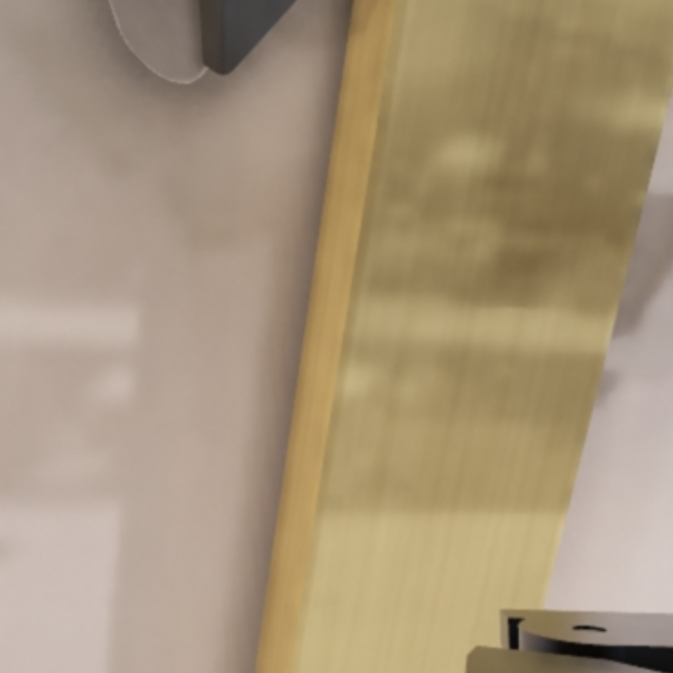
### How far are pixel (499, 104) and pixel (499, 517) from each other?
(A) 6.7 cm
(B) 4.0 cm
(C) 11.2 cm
(A)

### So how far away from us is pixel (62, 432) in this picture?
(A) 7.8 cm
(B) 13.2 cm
(B)

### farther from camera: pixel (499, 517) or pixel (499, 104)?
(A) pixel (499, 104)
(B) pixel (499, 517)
(B)

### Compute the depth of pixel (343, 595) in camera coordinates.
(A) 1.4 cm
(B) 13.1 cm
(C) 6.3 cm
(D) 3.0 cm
(B)

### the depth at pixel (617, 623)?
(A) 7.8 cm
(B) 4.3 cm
(A)

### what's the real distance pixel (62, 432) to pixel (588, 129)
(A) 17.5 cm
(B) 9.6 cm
(B)

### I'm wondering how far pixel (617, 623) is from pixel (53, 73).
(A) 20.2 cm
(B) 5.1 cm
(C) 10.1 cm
(C)

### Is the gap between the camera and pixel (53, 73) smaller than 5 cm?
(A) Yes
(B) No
(B)

